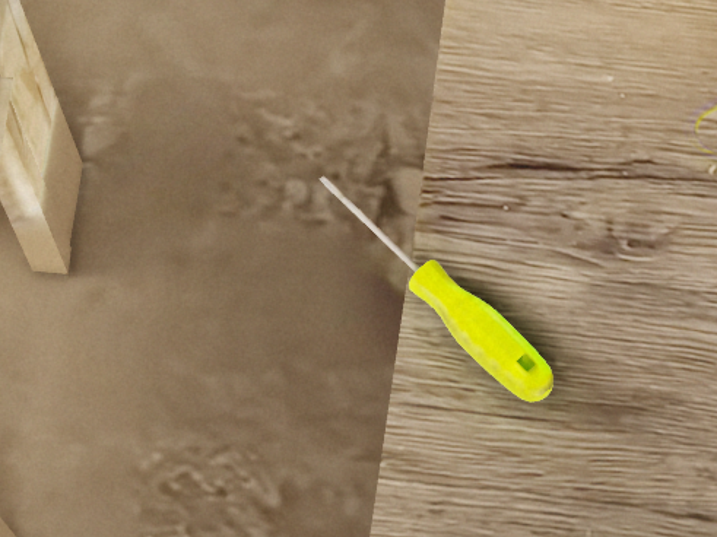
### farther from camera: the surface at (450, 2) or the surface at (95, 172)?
surface at (95, 172)

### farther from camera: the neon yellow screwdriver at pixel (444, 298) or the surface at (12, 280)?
surface at (12, 280)

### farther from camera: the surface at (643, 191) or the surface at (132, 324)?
surface at (132, 324)

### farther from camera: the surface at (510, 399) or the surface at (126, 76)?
surface at (126, 76)

